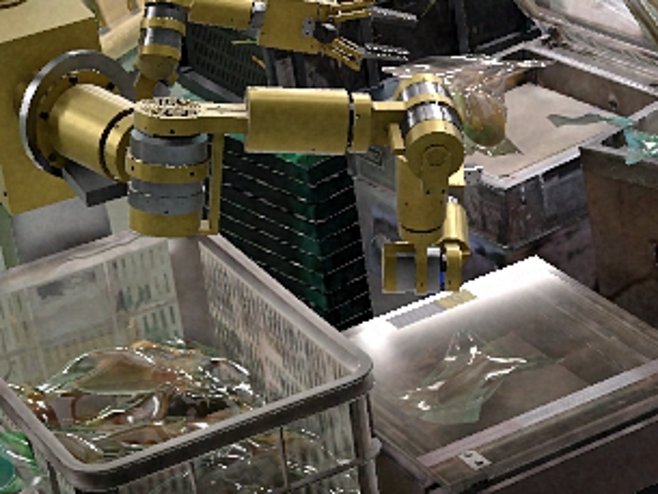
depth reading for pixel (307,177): 465 centimetres.
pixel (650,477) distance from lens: 357 centimetres.
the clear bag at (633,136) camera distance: 385 centimetres.
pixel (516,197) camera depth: 426 centimetres.
